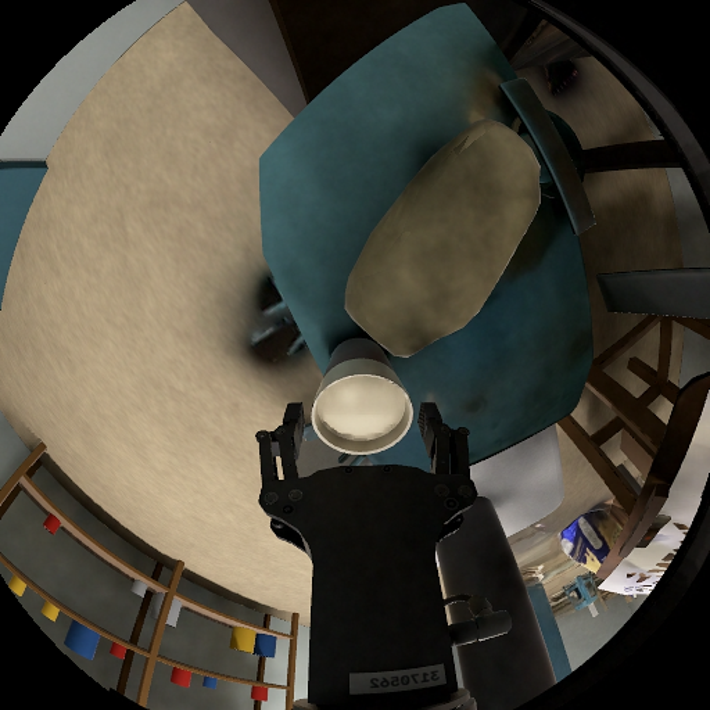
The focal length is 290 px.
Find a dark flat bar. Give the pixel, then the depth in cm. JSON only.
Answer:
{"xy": [560, 157], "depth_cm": 13.2}

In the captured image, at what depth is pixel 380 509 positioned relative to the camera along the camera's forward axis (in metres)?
0.099

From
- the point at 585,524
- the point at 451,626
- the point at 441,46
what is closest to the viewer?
the point at 451,626

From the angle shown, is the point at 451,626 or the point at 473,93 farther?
the point at 473,93

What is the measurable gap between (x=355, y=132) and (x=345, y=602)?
252mm

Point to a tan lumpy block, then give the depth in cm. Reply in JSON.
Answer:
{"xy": [419, 250], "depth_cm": 12.8}

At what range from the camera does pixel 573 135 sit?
4.97 inches

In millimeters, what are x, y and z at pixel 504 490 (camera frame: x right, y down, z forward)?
(279, 253, 446)

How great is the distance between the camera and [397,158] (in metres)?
0.170

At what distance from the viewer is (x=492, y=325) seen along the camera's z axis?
0.226 m

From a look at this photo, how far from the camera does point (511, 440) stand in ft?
0.935

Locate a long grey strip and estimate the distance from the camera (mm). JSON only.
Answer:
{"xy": [656, 289], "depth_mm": 142}

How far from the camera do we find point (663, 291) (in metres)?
0.136

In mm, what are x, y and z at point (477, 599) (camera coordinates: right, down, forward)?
(46, 93, 74)

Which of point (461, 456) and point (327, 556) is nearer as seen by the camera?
point (327, 556)

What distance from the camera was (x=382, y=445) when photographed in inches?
7.18

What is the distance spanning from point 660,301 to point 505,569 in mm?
406

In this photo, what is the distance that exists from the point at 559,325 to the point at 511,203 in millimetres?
166

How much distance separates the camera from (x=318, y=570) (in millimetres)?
76

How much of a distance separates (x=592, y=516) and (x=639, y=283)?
5.532 ft
